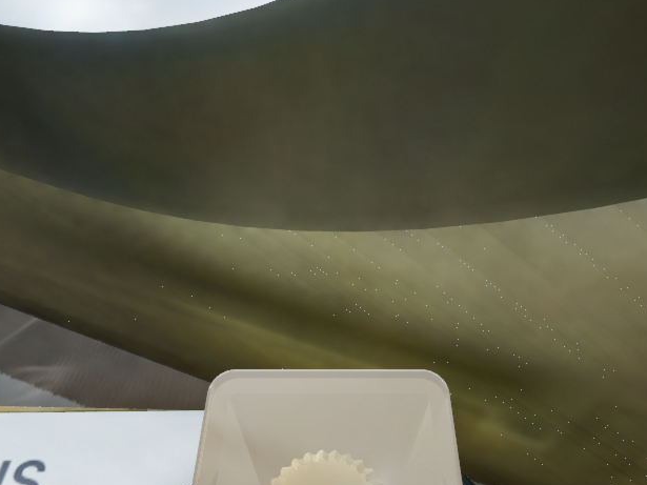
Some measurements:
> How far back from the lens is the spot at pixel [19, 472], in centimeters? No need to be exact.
11cm
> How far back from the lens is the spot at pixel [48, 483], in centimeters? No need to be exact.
10cm
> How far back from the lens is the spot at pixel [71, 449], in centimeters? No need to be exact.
11cm
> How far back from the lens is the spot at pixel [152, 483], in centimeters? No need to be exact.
10cm
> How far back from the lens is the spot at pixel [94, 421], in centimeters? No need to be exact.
11cm
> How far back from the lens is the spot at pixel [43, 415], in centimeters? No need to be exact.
11cm
